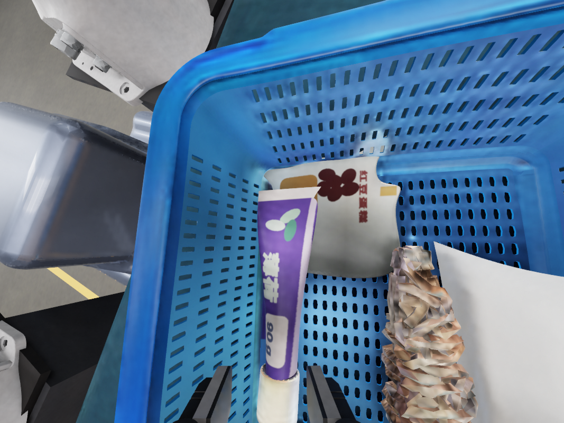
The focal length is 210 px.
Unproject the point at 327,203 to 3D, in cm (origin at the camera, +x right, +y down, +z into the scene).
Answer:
(3.5, -0.6, 17.0)

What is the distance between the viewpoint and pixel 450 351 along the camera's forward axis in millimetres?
118

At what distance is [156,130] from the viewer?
0.12 meters

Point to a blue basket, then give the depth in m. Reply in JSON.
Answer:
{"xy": [232, 126], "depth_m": 0.143}

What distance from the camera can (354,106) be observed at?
0.13 metres

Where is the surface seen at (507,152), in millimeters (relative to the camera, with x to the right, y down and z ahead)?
(158, -42, 158)

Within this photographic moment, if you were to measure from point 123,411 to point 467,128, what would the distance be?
0.797 ft

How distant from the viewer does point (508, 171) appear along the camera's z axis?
16.0cm

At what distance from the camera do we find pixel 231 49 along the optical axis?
11.1 centimetres

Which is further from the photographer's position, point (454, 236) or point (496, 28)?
point (454, 236)

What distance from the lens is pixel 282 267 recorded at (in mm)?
162

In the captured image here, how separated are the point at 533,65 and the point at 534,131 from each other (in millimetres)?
58

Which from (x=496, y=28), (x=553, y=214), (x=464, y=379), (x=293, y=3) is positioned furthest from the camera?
(x=293, y=3)

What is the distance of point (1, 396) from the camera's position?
220mm

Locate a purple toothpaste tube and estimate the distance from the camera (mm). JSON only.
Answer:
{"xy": [279, 222], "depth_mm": 172}

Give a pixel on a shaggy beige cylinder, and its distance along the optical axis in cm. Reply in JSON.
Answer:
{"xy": [420, 318], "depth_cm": 12.2}

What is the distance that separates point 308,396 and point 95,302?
463 millimetres

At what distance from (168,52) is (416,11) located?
0.24 m

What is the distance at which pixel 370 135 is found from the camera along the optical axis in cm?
15.2

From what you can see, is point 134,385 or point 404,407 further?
point 404,407
